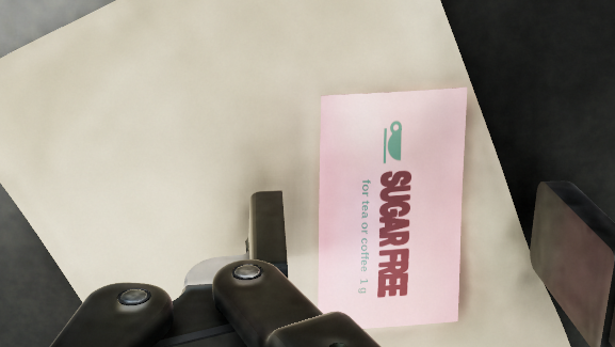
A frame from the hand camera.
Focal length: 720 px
| the pink sweetener packet @ x=372, y=173 distance to camera | 16.5 cm |
| the point at x=575, y=147 z distance from camera | 16.9 cm |
| dist the point at x=575, y=147 to the pink sweetener packet @ x=372, y=173 | 4.8 cm |
| the point at x=235, y=225 ↔ the point at x=473, y=139 distance | 5.9 cm |
| the point at x=581, y=25 to the point at x=204, y=273 dist | 9.7 cm |
